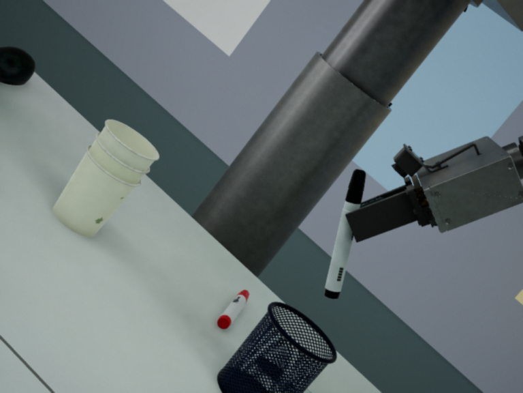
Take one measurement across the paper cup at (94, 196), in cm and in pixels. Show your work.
Actual size ≈ 6.2 cm
Edges: (70, 179), (115, 211)
Apparent size = sqrt((115 - 70)^2 + (211 - 179)^2) = 55 px
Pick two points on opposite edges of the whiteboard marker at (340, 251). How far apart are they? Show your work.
Actual size ≈ 10.0 cm
Edges: (330, 298), (352, 203)
Apparent size = sqrt((352 - 330)^2 + (298 - 203)^2) = 98 px
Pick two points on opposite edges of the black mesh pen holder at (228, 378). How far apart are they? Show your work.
Actual size ≈ 8.1 cm
Edges: (245, 340), (307, 386)
Apparent size = sqrt((307 - 245)^2 + (386 - 340)^2) = 77 px
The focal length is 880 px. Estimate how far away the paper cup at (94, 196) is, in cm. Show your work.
Distance from the camera = focal length * actual size / apparent size = 880 * 6.2 / 55 = 99.2 cm
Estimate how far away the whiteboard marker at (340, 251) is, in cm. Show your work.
Distance from the camera = focal length * actual size / apparent size = 880 * 10.0 / 98 = 89.8 cm
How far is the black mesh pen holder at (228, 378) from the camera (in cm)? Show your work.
Distance from the camera = focal length * actual size / apparent size = 880 * 8.1 / 77 = 92.6 cm
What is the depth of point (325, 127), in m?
1.384
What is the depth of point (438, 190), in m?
0.789
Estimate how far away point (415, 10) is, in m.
1.341
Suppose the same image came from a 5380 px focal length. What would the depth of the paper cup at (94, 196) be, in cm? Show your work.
Distance from the camera = focal length * actual size / apparent size = 5380 * 6.2 / 55 = 606.5 cm
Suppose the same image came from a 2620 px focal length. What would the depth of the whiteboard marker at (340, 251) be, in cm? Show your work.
Distance from the camera = focal length * actual size / apparent size = 2620 * 10.0 / 98 = 267.3 cm
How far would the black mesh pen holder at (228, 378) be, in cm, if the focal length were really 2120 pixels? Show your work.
Distance from the camera = focal length * actual size / apparent size = 2120 * 8.1 / 77 = 223.0 cm
